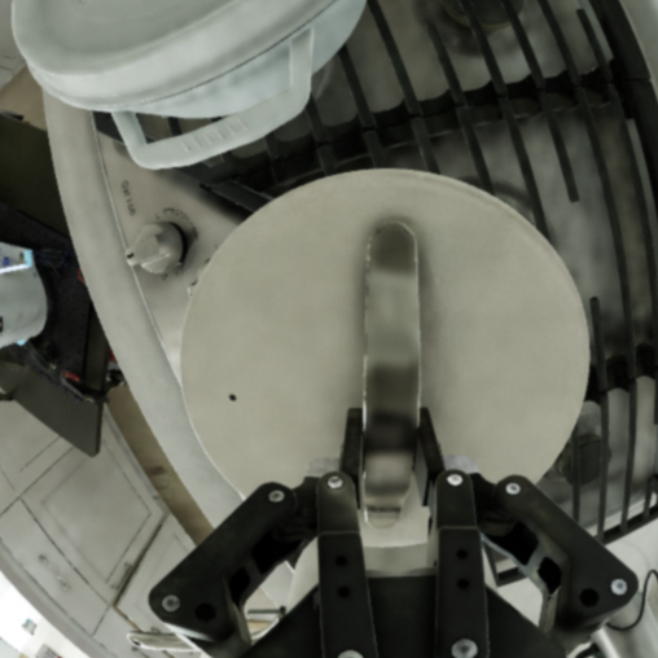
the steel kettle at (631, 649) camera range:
33 centimetres
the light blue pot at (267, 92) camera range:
20 centimetres
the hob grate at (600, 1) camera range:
18 centimetres
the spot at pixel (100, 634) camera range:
89 centimetres
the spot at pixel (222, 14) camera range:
11 centimetres
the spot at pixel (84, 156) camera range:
31 centimetres
